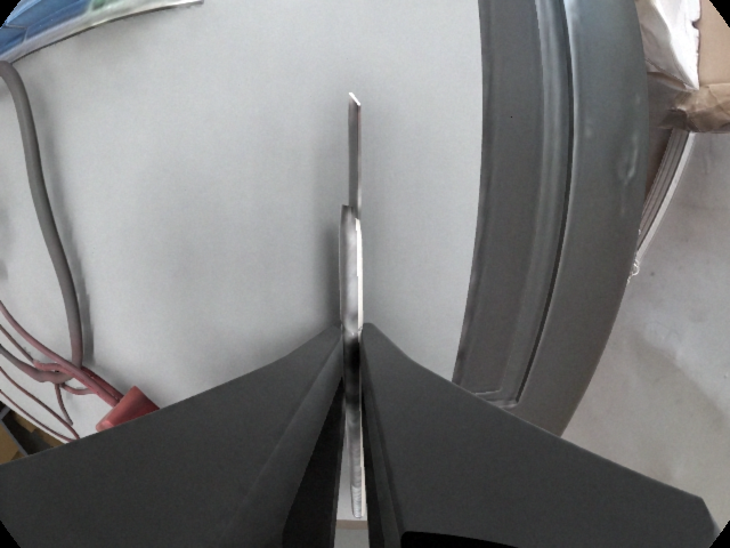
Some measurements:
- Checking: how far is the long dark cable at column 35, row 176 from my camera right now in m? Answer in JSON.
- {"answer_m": 0.053}
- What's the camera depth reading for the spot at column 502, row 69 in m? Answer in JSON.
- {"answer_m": 0.072}
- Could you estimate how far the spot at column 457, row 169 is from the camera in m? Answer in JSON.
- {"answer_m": 0.069}
